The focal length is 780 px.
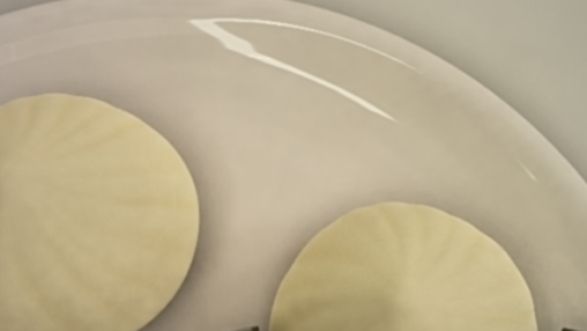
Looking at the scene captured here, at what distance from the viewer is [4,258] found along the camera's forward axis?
21.7cm

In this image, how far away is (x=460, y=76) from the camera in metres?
0.255

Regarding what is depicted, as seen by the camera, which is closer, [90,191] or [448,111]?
[90,191]

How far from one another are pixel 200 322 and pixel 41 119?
77 mm

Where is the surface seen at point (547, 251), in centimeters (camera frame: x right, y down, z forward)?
(8.0, 2.7, 23.8)

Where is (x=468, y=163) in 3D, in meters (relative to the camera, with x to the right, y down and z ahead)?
(0.058, -0.001, 0.254)

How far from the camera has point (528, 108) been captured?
27.9cm

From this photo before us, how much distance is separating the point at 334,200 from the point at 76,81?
0.323ft

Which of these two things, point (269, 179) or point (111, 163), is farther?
point (269, 179)

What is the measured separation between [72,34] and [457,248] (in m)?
0.154

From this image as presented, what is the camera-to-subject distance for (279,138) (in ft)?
0.895

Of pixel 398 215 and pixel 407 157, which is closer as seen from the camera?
pixel 398 215

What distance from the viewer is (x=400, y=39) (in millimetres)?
263

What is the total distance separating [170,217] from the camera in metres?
0.235

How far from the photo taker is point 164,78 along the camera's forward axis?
0.281m

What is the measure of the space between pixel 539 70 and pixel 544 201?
6.6 cm

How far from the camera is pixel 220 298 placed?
25.2 centimetres
